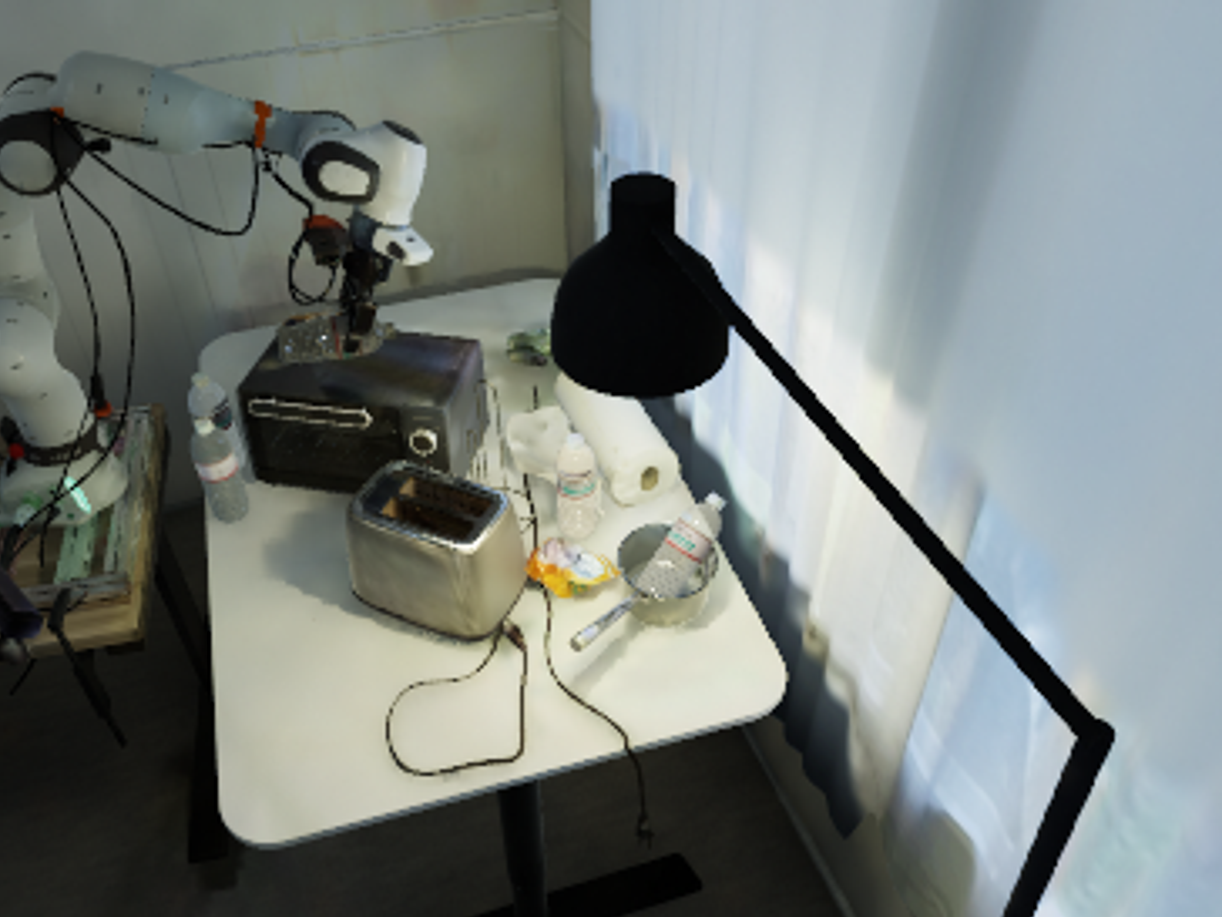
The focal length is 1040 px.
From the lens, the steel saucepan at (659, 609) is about 1.52 metres away.
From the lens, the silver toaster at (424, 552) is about 1.45 metres away.
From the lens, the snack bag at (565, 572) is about 1.58 metres away.
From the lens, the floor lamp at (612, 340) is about 1.01 metres away.
